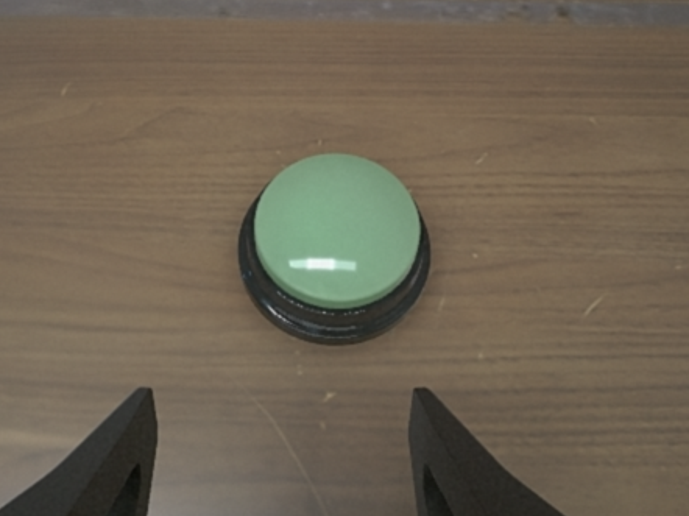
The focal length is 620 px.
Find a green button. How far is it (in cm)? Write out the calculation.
Location: (357, 265)
Endpoints: (267, 184), (402, 319)
Span in the image = sqrt((402 - 267)**2 + (319 - 184)**2) = 191 px
Physical span ~ 8.3 cm
Distance from the camera = focal length * physical span / span in the image = 620 * 8.3 / 191 = 26.9 cm
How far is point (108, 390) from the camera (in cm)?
26.4
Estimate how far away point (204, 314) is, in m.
0.280
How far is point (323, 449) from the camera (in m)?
0.253
